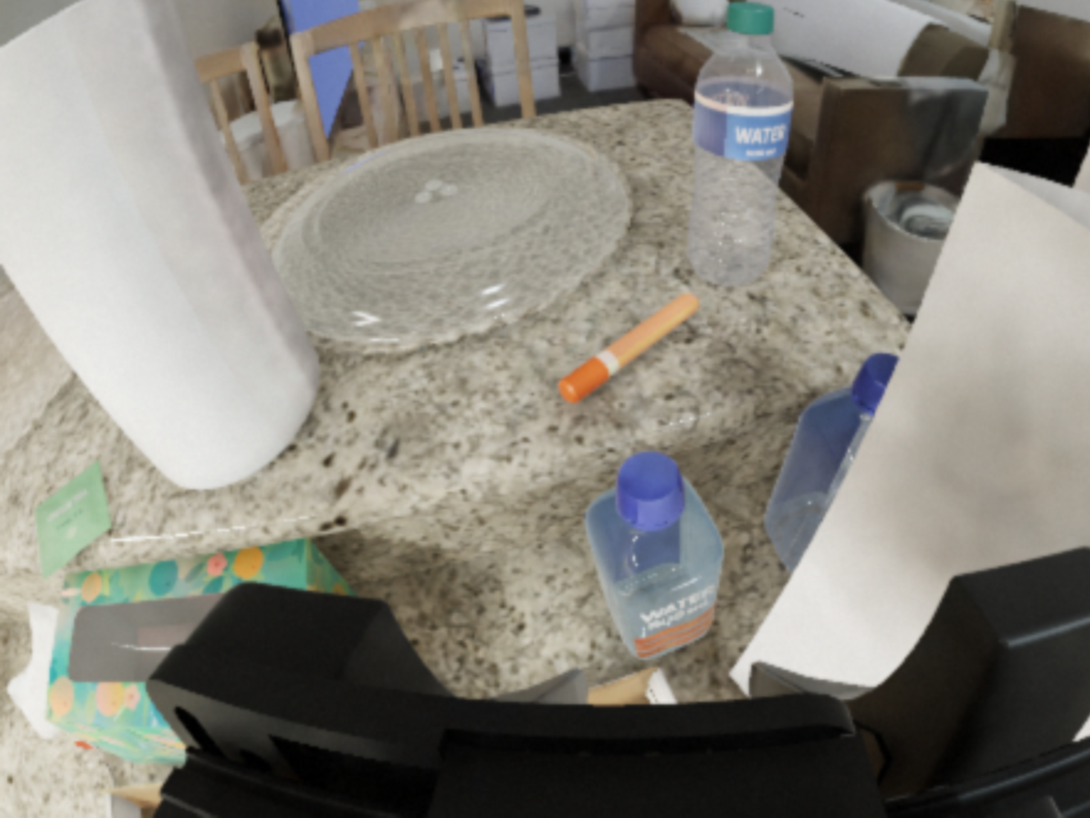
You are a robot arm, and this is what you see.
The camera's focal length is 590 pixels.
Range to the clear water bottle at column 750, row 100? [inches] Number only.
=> 12.9
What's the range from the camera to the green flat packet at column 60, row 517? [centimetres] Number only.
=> 26.3
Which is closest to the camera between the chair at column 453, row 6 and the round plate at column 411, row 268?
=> round plate
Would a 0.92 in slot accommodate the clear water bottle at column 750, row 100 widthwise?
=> No
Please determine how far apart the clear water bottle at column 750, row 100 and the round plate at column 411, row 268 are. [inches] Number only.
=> 10.2
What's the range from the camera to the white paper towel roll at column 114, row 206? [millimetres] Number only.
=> 183
